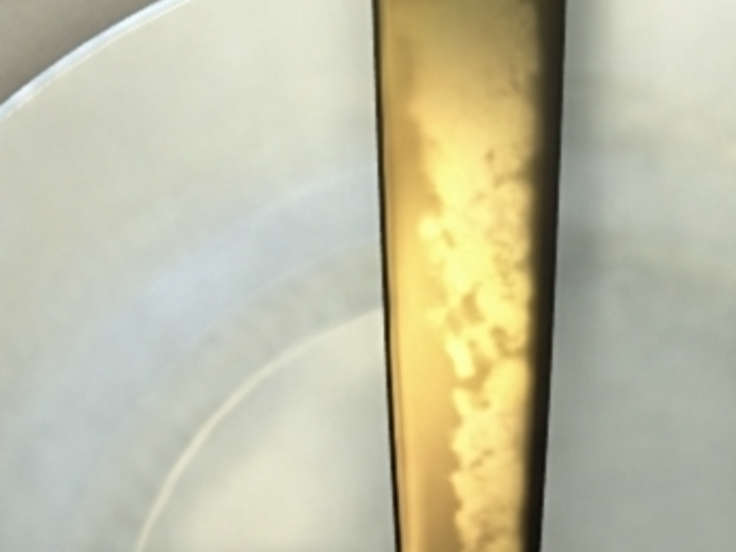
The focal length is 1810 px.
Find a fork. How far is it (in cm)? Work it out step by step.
Position in the image: (466, 256)
Edge pixels: (386, 379), (549, 379)
Size in pixels = 549 - 386 = 163 px
Physical size: about 1.5 cm
Depth = focal length * physical size / size in pixels = 1810 * 1.5 / 163 = 16.7 cm
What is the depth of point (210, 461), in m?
0.211
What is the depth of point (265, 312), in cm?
21.0
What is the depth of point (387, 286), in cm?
17.0
